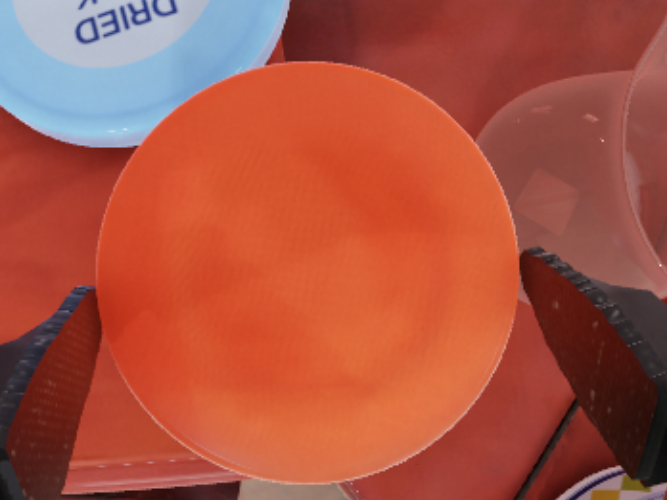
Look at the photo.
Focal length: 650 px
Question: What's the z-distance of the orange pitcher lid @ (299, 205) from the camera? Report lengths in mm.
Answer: 128 millimetres.

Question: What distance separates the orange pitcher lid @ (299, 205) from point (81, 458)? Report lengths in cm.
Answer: 13.3 centimetres.

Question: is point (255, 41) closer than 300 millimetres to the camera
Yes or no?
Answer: Yes.

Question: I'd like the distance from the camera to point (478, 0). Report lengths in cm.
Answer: 37.3 centimetres.

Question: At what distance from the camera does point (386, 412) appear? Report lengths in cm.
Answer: 12.9 centimetres.

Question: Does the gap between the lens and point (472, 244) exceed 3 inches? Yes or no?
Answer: Yes.

